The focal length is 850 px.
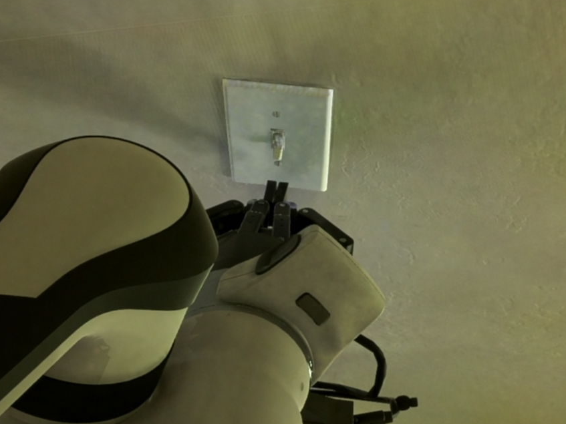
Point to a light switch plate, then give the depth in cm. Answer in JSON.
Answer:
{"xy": [285, 112], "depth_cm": 62.7}

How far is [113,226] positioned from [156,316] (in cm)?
4.7

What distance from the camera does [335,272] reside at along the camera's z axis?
1.524 feet

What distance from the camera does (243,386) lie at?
40.6cm

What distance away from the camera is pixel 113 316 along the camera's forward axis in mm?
339

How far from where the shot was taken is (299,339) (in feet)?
1.536

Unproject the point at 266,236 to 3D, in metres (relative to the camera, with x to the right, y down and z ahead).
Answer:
(-0.010, 0.016, 0.544)

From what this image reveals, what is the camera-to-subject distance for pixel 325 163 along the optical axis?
0.672 metres

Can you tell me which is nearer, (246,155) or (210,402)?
(210,402)

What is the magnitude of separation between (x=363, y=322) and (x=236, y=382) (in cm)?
9.9

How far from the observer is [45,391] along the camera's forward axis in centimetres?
36.4

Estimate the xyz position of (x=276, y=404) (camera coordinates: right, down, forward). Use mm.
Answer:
(-3, 94, 410)

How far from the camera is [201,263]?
364mm

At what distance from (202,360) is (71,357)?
81mm

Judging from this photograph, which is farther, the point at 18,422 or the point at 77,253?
the point at 18,422

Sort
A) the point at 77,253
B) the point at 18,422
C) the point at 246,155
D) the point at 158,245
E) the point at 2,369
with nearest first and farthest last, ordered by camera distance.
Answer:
the point at 2,369
the point at 77,253
the point at 158,245
the point at 18,422
the point at 246,155

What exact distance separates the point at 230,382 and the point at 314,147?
28.7 cm

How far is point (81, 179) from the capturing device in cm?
34.8
